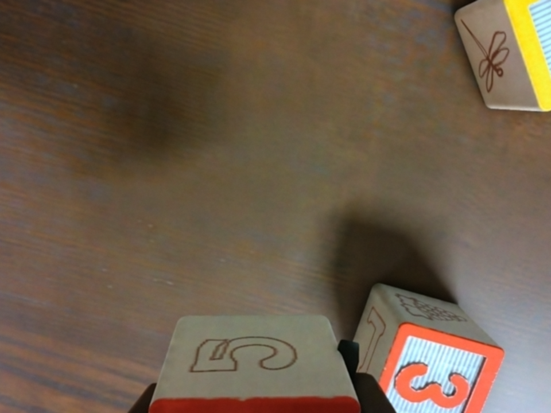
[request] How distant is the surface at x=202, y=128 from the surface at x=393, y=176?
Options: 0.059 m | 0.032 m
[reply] 0.059 m
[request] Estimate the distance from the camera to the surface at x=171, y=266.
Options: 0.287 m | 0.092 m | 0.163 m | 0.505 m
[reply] 0.163 m
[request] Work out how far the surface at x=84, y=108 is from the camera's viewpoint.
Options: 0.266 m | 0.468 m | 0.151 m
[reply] 0.151 m
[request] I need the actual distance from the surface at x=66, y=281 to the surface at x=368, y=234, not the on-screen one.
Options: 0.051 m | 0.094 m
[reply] 0.094 m
